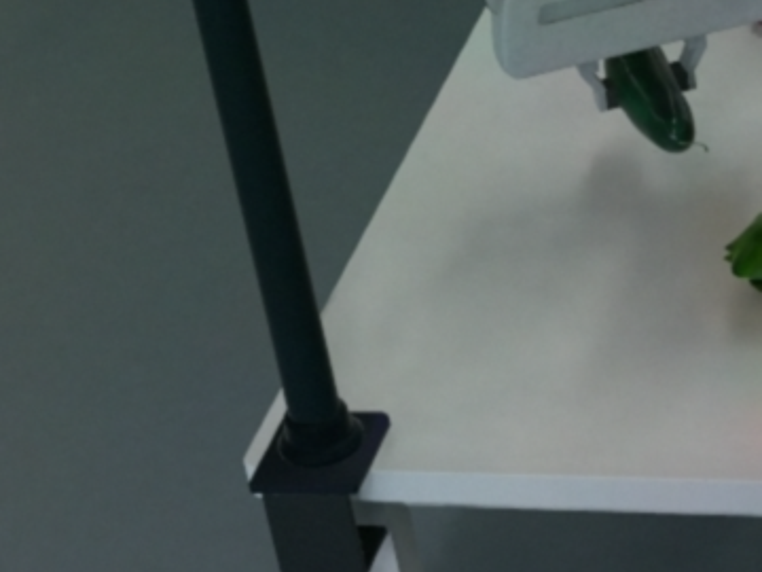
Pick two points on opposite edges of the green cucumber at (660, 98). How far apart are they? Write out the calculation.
Real size: about 4.2 cm
Edges: (626, 114), (681, 89)
Apparent size = sqrt((681 - 626)^2 + (114 - 89)^2) = 60 px
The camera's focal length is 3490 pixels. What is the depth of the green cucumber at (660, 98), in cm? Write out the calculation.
Depth = focal length * real size / apparent size = 3490 * 4.2 / 60 = 244.3 cm
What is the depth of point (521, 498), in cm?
225.9
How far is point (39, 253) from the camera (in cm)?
414.7
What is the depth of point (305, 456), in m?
2.290
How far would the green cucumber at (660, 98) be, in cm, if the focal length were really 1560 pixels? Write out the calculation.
Depth = focal length * real size / apparent size = 1560 * 4.2 / 60 = 109.2 cm
